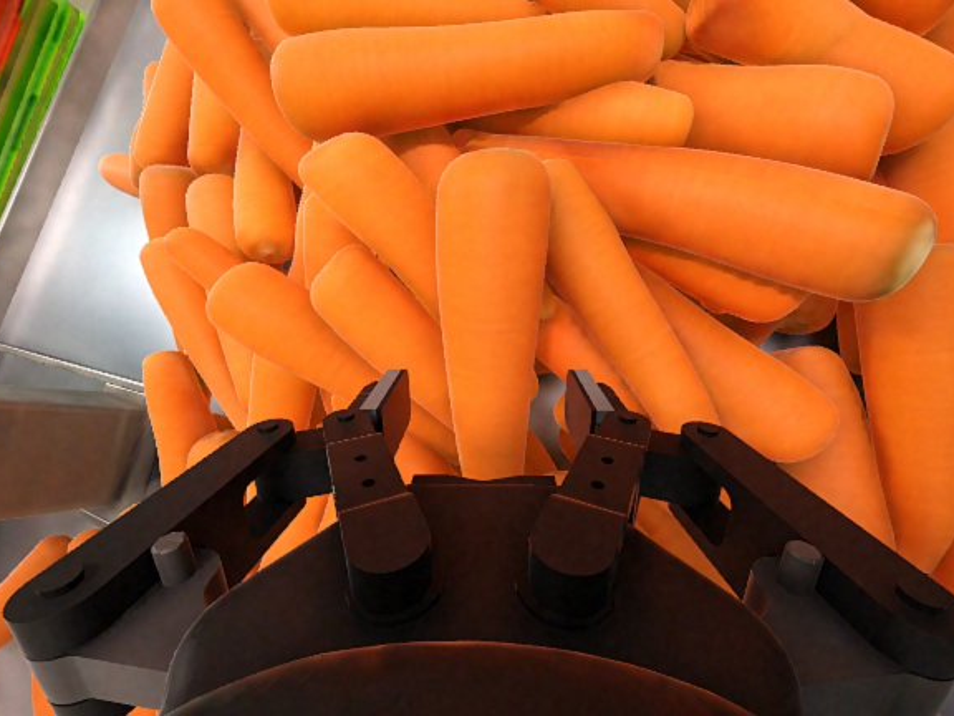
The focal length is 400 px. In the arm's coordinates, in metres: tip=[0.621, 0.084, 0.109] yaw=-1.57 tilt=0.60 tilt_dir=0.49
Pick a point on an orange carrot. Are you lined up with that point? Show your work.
Orange carrot: pixel (865, 247)
Where the gripper would land if lowered vertically: (509, 401)
Offset right in the picture ≈ 0.131 m
Offset up in the picture ≈ 0.049 m
Picture right, in the arm's axes = (cos(yaw), sin(yaw)) = (cos(-1.57), sin(-1.57)) = (0.001, -1.000)
Picture up, in the arm's axes = (-sin(yaw), cos(yaw)) = (1.000, 0.001)
Move = offset right × picture right + offset up × picture up = 0.131 × (0.001, -1.000) + 0.049 × (1.000, 0.001) = (0.049, -0.131) m
Goal = tip + move = (0.621, 0.084) + (0.049, -0.131) = (0.670, -0.047) m
Length of the move = √(0.049² + (-0.131)²) = 0.140 m
Lined up (within 0.02 m)? 0.140 ≥ 0.02, so no
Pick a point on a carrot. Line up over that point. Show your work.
Carrot: pixel (558, 67)
Where the gripper would land if lowered vertically: (509, 401)
Offset right in the picture ≈ 0.031 m
Offset up in the picture ≈ 0.141 m
Picture right, in the arm's axes = (cos(yaw), sin(yaw)) = (cos(-1.57), sin(-1.57)) = (0.001, -1.000)
Picture up, in the arm's axes = (-sin(yaw), cos(yaw)) = (1.000, 0.001)
Move = offset right × picture right + offset up × picture up = 0.031 × (0.001, -1.000) + 0.141 × (1.000, 0.001) = (0.141, -0.031) m
Goal = tip + move = (0.621, 0.084) + (0.141, -0.031) = (0.762, 0.053) m
Length of the move = √(0.141² + (-0.031)²) = 0.144 m
Lined up before the move (within 0.02 m)? 0.144 ≥ 0.02, so no
